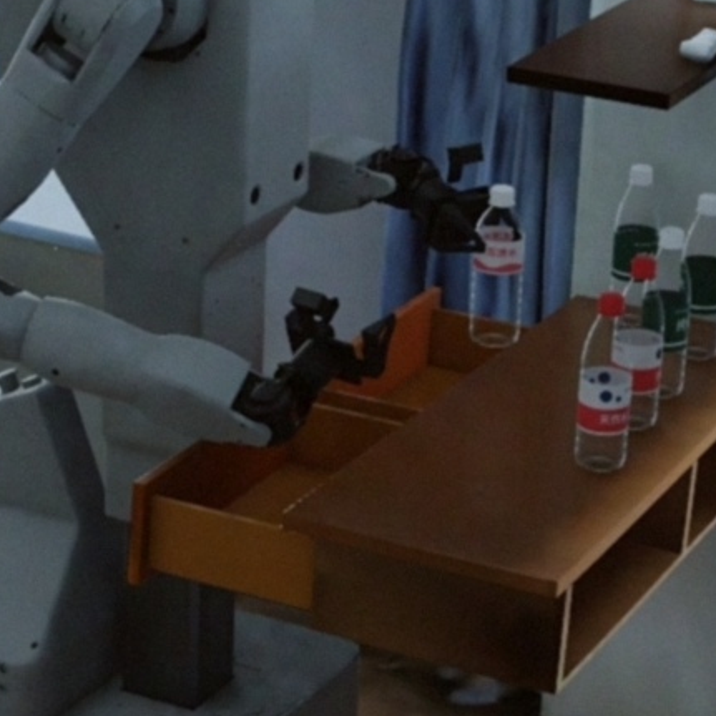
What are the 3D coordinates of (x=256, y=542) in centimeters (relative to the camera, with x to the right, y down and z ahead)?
(-12.4, 22.5, 354.6)

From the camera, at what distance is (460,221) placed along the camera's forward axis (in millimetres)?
3826

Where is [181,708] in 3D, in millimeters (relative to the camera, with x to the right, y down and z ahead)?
(-248, 494, 4083)

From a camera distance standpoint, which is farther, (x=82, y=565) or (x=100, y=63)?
(x=82, y=565)

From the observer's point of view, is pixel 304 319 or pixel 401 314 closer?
pixel 304 319

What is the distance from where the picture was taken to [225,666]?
13.584 ft

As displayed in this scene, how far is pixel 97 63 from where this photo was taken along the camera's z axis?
139.77 inches

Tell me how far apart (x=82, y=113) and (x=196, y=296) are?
34.2 centimetres

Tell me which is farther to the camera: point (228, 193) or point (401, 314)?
point (401, 314)

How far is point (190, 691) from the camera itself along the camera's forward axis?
160.33 inches

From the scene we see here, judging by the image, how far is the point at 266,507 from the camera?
3.804 metres

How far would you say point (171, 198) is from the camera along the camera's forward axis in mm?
3787

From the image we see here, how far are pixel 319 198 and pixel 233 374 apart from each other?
47.0 centimetres

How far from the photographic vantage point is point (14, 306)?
362.4 centimetres

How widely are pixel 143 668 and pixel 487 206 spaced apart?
2.701 feet

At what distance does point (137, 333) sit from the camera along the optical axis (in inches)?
142.82

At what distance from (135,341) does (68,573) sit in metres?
0.556

